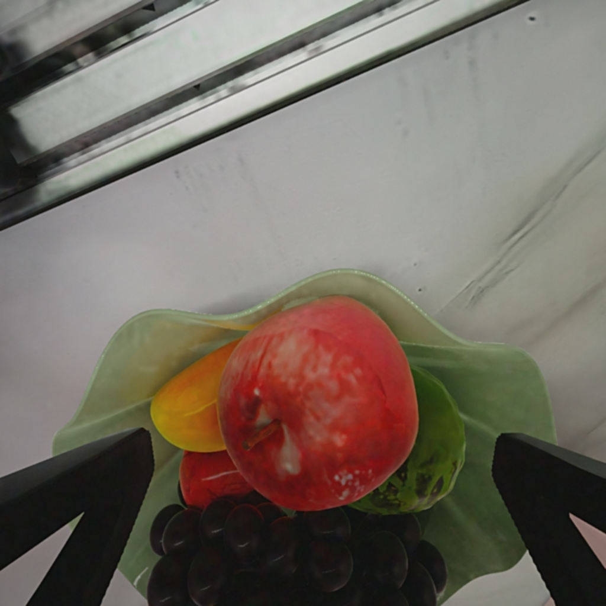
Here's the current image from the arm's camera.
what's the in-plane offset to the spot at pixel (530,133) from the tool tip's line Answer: Right 96mm / up 93mm.
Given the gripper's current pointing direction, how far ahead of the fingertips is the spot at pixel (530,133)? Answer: 89mm.
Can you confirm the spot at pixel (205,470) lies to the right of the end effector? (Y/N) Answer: N.
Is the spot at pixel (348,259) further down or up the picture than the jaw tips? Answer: Up.
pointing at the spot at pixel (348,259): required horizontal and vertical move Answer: Right 19mm / up 36mm.
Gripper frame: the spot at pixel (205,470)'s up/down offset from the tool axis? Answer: Down 62mm.
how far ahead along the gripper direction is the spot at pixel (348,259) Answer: 98mm.
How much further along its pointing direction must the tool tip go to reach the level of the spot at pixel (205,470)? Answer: 64mm.
